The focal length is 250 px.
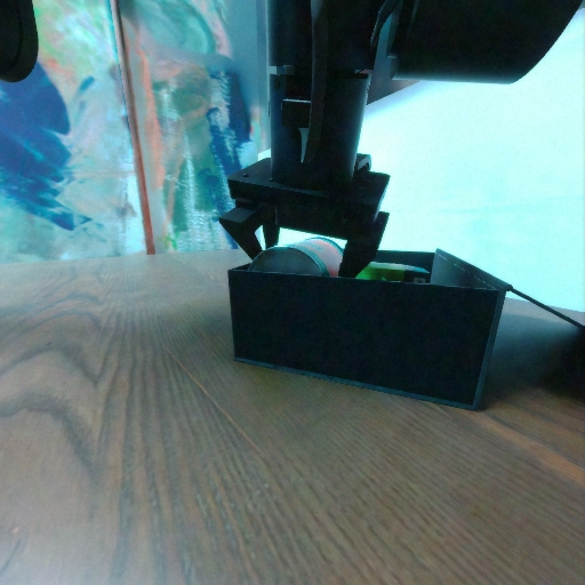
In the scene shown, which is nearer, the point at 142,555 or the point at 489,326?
the point at 142,555

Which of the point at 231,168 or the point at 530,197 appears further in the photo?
the point at 231,168

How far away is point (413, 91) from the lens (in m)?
0.503

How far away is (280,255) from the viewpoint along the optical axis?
0.186 metres

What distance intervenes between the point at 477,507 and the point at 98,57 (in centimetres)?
116.6

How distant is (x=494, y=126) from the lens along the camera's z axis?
16.12 inches

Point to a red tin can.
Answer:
(314, 250)

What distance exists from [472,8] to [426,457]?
0.653ft

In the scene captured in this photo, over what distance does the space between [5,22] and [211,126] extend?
87.1cm

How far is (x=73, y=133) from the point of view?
723mm

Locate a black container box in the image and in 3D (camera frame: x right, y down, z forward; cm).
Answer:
[290, 313], at (-0.1, 1.6, 19.0)

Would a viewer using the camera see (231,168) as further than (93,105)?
Yes

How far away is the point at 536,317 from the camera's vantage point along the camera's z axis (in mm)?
320

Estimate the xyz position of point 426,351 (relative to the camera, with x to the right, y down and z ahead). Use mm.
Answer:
(88, 38, 163)

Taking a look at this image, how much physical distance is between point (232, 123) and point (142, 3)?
37.0cm

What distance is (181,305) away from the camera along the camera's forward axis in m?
0.356

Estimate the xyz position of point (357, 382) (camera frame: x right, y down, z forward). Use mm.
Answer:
(48, 66, 185)

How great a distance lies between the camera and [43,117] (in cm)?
68.5

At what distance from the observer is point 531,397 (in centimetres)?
17.4
